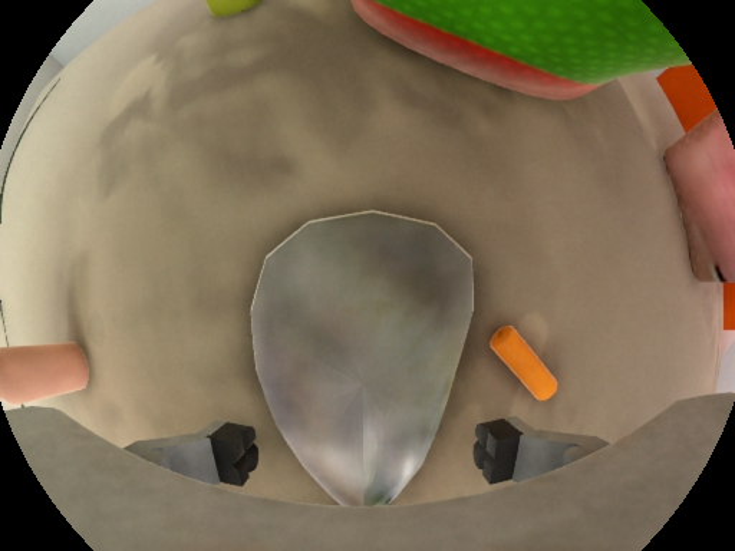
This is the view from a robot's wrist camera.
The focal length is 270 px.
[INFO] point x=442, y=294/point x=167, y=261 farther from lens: point x=167, y=261
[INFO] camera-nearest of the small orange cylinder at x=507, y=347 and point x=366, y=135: the small orange cylinder at x=507, y=347
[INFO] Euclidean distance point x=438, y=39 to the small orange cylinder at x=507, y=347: 165 mm
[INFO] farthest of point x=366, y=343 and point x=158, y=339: point x=158, y=339
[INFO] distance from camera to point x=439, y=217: 115 mm
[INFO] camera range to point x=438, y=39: 106 mm
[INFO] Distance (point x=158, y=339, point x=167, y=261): 41 mm
